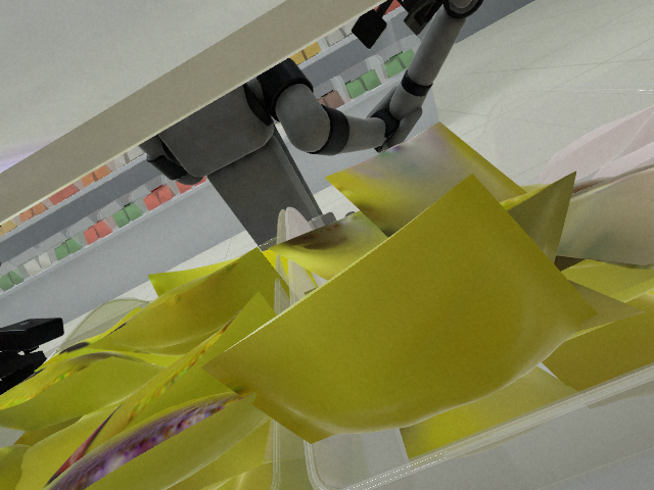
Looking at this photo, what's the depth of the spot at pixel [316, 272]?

Roughly 0.198 m

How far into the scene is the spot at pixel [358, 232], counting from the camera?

Roughly 0.175 m

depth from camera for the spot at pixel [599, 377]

Roughly 0.154 m

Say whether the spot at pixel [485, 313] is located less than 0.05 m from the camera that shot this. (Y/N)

N

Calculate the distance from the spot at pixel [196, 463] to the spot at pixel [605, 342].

Roughly 0.219 m

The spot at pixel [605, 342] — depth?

Roughly 0.161 m

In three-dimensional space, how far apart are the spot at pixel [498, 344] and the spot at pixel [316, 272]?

Roughly 0.139 m

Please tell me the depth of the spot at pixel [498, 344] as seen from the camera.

Roughly 0.069 m

